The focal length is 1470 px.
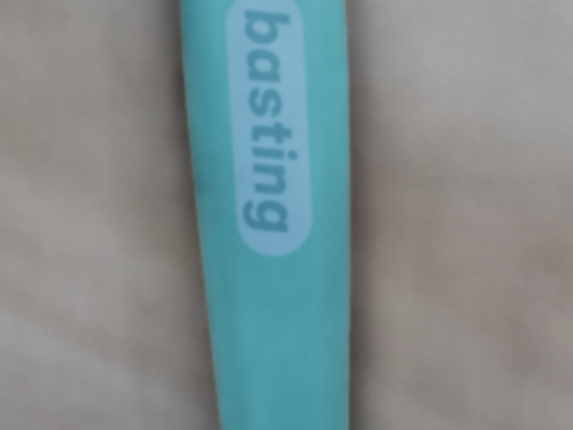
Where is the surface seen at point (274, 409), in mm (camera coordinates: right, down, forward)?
(-1, 19, 141)

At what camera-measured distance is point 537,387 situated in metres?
0.151

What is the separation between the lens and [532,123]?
0.468ft

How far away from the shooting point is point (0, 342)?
0.147 meters

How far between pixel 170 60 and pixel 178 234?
0.69 inches

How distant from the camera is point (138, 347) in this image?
0.148 meters

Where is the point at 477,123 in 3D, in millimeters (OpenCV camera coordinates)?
(18, -9, 142)

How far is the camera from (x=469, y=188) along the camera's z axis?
14.4cm

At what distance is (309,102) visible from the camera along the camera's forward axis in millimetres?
133

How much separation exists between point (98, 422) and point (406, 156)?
0.136 feet

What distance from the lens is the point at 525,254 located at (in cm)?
14.7

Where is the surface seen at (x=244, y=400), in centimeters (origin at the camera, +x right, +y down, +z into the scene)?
(-0.4, 1.8, 14.1)

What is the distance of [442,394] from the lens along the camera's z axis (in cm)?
15.1

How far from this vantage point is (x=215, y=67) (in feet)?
0.432
